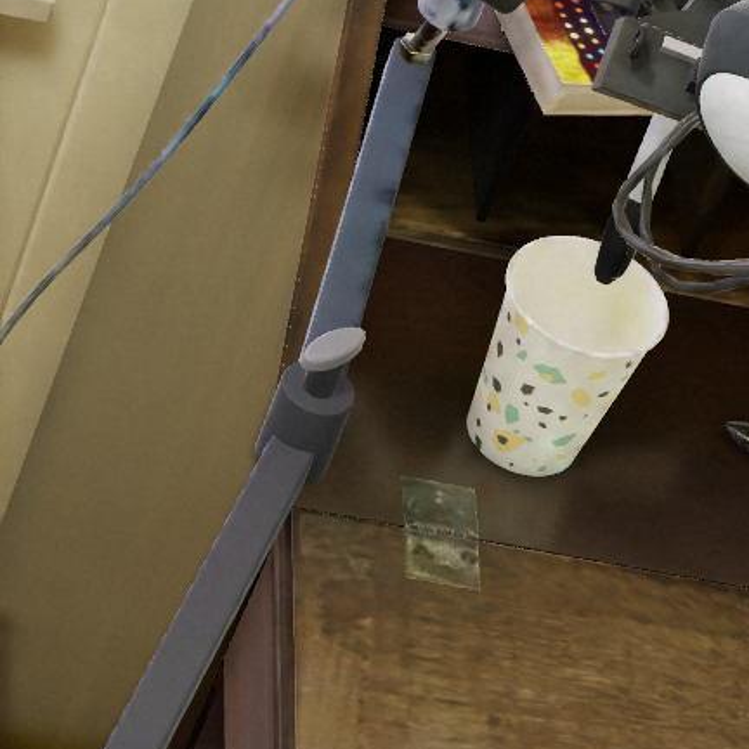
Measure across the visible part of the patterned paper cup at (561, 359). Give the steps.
Actual span ≈ 7.6 cm
Edge pixels: (499, 314), (615, 398)
Span in pixels = √((615 − 499)² + (398 − 314)²) = 143 px
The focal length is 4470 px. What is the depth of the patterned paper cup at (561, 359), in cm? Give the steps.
Depth = focal length × actual span / span in pixels = 4470 × 7.6 / 143 = 237.6 cm
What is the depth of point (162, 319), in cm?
262.3
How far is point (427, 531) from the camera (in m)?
2.322
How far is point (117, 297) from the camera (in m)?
2.778
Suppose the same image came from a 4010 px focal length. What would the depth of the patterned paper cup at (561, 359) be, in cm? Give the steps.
Depth = focal length × actual span / span in pixels = 4010 × 7.6 / 143 = 213.1 cm
